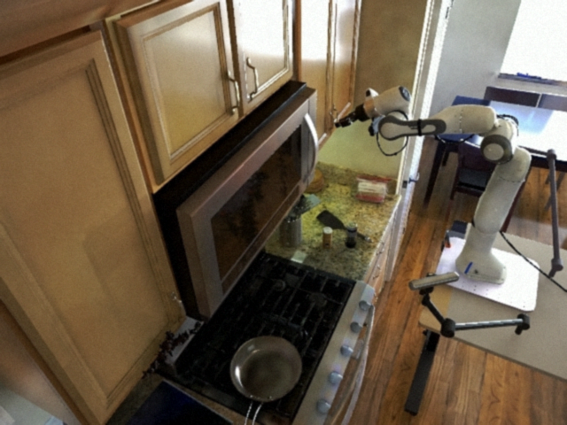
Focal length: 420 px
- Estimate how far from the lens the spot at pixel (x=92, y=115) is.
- 0.758 metres
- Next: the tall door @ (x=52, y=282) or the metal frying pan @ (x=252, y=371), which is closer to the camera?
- The tall door
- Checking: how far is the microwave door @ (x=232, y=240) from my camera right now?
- 1.198 metres
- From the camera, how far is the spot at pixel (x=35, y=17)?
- 0.599 metres
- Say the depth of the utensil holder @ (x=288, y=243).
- 2.164 metres
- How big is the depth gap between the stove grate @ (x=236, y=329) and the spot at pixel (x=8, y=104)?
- 1.174 metres
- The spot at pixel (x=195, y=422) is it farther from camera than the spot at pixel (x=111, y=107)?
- Yes
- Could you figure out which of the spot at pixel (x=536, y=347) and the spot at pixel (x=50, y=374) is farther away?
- The spot at pixel (x=536, y=347)
